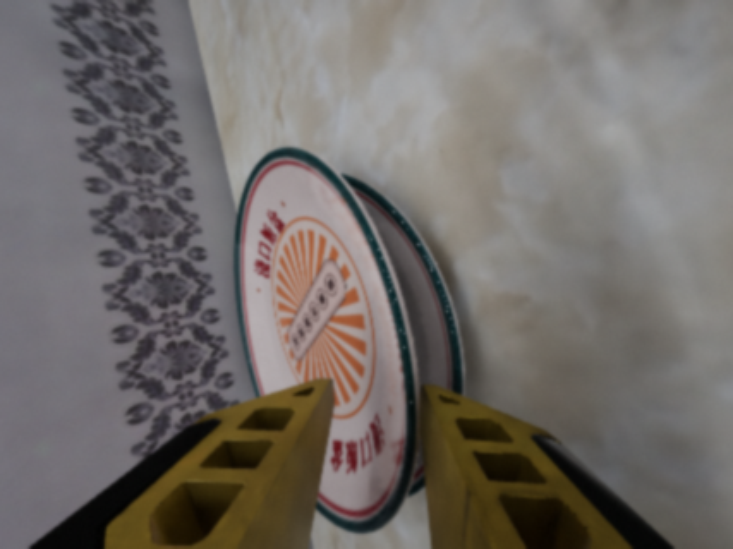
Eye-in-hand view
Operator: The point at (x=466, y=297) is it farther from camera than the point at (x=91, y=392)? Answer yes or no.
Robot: no
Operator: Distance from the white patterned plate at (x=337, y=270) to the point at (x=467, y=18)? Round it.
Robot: 12 centimeters
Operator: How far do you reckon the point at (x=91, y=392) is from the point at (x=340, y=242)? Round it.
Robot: 21 centimeters
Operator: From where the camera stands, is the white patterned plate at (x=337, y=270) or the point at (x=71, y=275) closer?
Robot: the white patterned plate at (x=337, y=270)
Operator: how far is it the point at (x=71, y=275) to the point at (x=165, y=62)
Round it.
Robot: 23 centimeters
